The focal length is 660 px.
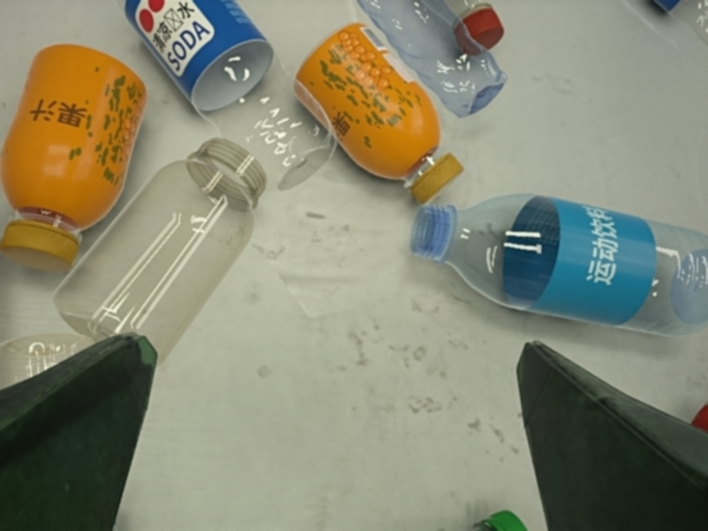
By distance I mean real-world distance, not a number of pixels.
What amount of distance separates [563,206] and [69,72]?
29.2 centimetres

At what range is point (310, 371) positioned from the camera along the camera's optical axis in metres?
0.398

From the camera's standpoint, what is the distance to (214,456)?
0.366m

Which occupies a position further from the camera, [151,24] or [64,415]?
[151,24]

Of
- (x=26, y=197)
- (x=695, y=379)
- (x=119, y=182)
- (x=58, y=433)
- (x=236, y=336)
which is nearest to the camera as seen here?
(x=58, y=433)

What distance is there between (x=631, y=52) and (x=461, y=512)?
41.6 centimetres

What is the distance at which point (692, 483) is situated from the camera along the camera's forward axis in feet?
0.249

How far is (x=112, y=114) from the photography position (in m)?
0.362

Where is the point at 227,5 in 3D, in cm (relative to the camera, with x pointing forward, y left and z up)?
(40.3, 7.7, 15.9)

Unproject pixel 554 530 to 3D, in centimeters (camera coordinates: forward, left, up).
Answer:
(12.4, -3.8, -5.0)

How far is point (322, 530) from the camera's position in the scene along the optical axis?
0.367 metres

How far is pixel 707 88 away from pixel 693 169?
9.1cm

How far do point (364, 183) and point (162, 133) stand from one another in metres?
0.137

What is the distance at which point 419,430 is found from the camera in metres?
0.402

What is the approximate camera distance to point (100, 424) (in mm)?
119

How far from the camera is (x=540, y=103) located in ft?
1.715

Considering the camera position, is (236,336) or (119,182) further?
(236,336)
